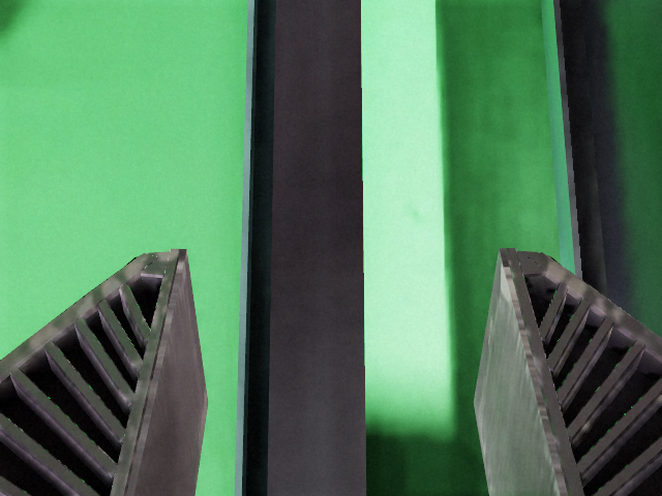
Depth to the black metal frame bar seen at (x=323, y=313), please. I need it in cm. 11.5 cm.
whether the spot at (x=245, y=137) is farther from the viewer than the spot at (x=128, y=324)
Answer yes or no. Yes.
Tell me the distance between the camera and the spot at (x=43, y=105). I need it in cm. 17.0 cm.
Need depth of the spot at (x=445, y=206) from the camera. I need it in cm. 16.5 cm.
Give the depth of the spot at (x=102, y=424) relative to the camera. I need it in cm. 6.7 cm.
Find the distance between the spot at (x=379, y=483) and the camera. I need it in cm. 15.2 cm.
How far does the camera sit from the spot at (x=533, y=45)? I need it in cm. 17.4 cm.
